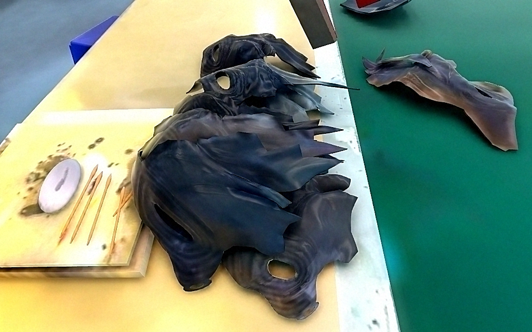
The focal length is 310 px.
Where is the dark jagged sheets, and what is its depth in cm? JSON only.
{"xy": [221, 173], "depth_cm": 19.7}
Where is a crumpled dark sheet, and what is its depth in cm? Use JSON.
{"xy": [254, 47], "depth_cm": 36.6}
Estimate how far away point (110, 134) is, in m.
0.291
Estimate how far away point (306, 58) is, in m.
0.395
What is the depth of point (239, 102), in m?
0.268
